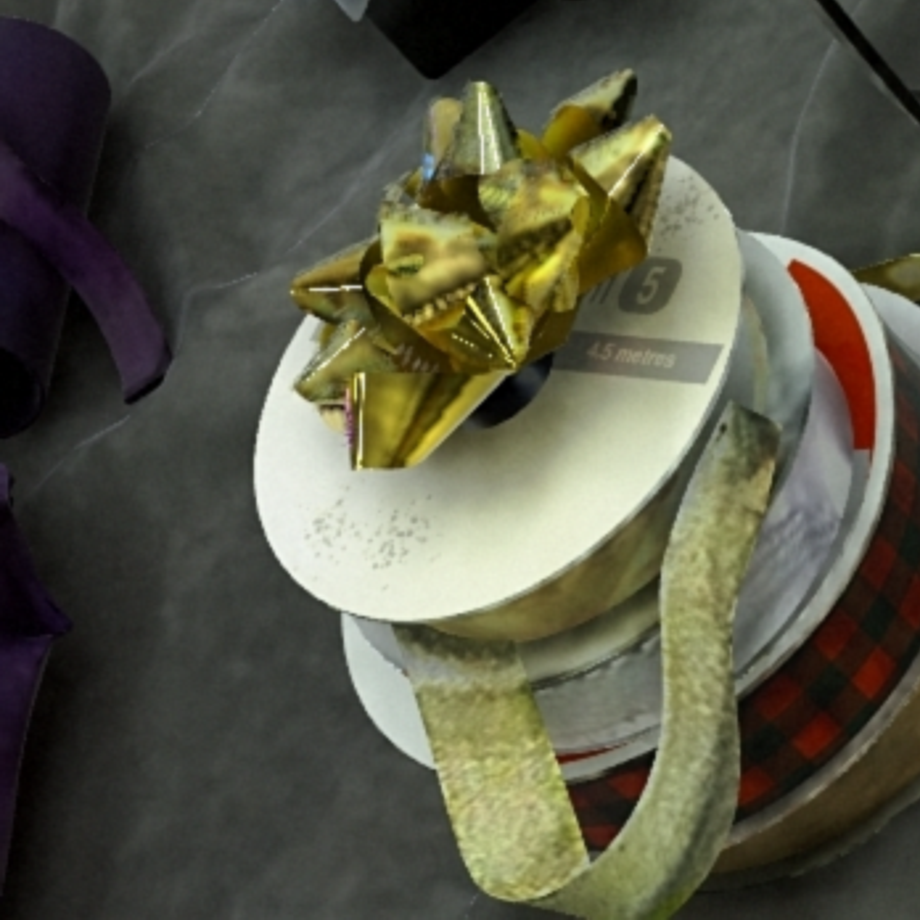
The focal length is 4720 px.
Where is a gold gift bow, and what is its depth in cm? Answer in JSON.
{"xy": [456, 263], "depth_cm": 65.4}
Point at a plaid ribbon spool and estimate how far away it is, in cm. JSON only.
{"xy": [849, 651], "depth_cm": 68.8}
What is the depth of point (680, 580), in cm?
65.3
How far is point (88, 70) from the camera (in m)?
0.89
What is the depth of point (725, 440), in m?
0.66
